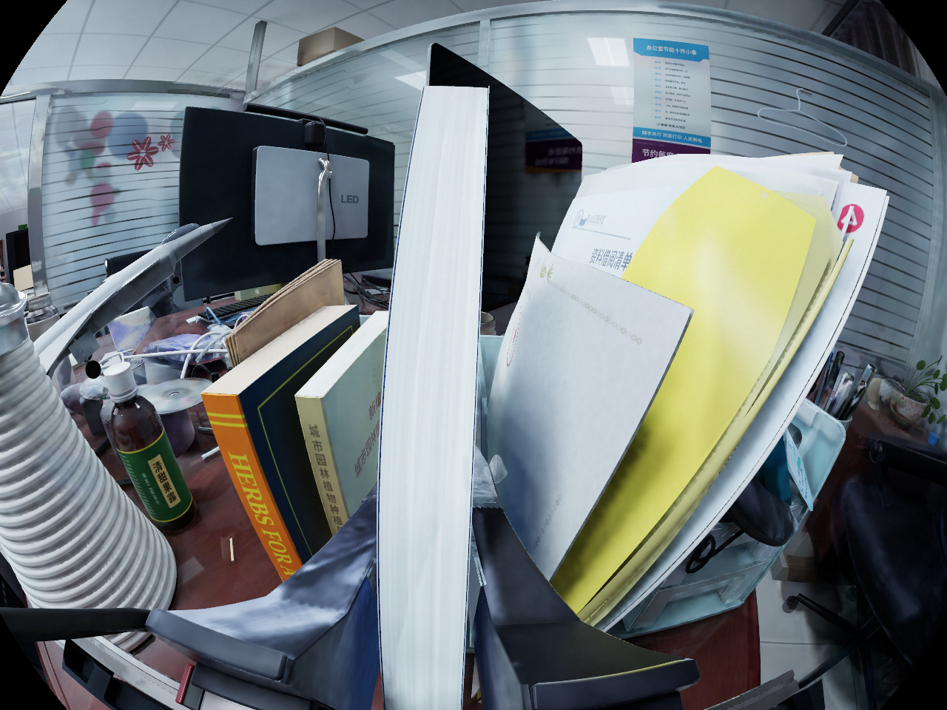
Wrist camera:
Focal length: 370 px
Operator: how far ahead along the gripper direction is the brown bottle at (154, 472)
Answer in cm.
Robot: The brown bottle at (154, 472) is 7 cm ahead.
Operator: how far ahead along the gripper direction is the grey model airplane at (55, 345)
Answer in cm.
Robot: The grey model airplane at (55, 345) is 10 cm ahead.
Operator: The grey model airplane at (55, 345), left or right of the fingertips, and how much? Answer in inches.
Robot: 16 in left, approximately.
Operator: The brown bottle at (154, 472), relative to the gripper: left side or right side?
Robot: Confirmed: left.
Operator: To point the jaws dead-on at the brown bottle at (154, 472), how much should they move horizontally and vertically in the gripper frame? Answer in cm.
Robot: To line the gripper up with the brown bottle at (154, 472) in its own frame, it should move 28 cm left and 13 cm down.
